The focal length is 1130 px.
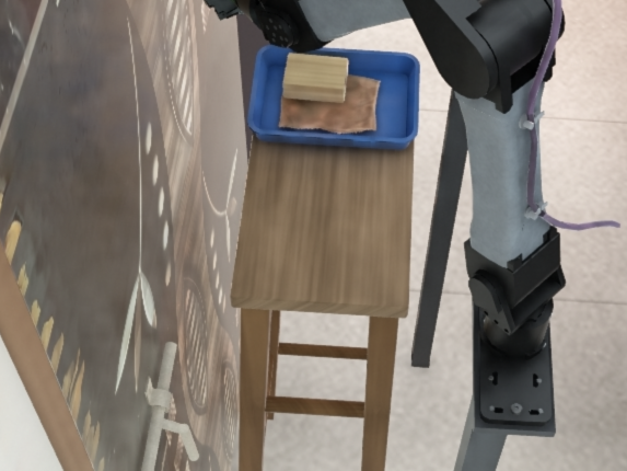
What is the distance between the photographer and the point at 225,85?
1.995 meters

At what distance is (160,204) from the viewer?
4.826 ft

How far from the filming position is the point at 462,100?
0.916 metres

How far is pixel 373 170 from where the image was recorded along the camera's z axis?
1.558 metres

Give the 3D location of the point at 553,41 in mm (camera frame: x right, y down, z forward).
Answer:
(184, -149, 855)

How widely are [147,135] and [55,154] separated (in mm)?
380

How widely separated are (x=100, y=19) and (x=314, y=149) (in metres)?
0.534

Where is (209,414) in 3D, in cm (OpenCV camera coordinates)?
(-19.3, 33.3, 211.0)

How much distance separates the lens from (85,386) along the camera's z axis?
1151 mm

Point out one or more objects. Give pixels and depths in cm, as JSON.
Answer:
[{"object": "wooden sanding block", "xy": [317, 73], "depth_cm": 160.6}, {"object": "cloth", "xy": [355, 112], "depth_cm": 161.0}]

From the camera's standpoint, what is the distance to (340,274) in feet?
4.793

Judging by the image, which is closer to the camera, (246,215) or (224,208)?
(246,215)

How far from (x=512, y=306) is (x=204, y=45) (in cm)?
84.0

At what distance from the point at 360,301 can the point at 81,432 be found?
42.8 cm

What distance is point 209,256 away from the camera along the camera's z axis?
1953mm

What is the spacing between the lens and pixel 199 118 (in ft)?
5.692

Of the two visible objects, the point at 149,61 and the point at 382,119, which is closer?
the point at 149,61

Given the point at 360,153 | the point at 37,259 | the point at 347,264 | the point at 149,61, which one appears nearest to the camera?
the point at 37,259
